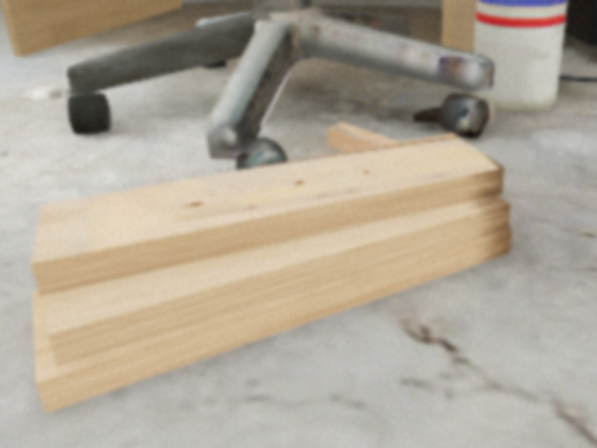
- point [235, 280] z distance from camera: 43.1 cm
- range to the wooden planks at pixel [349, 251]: 45.4 cm
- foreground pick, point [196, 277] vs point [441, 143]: point [196, 277]
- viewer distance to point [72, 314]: 41.3 cm
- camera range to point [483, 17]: 79.5 cm
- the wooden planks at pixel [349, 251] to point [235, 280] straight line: 8.6 cm
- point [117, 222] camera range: 46.2 cm
